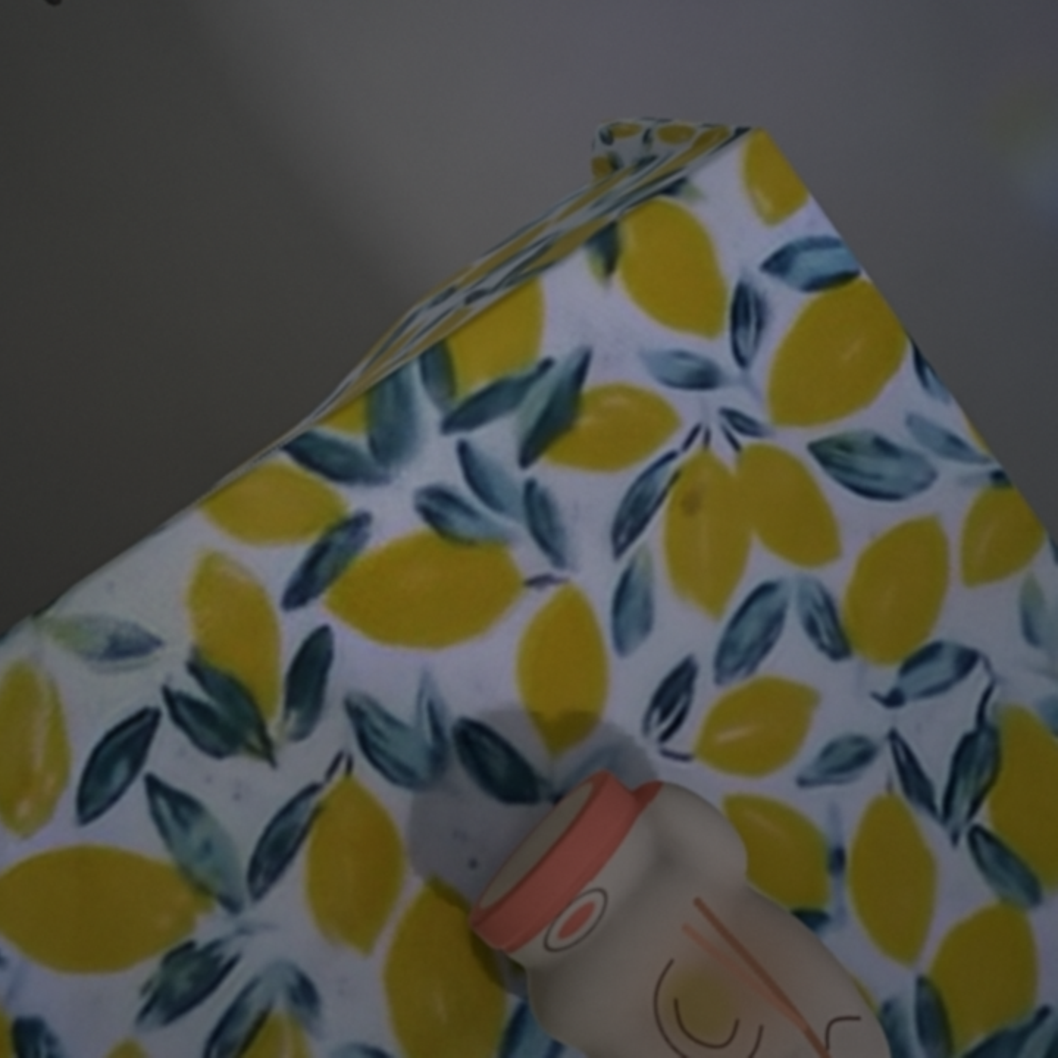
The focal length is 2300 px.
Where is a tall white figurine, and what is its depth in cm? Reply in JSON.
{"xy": [698, 970], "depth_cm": 83.2}
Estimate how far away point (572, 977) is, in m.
0.831
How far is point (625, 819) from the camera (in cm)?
84.6
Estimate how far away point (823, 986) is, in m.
0.840
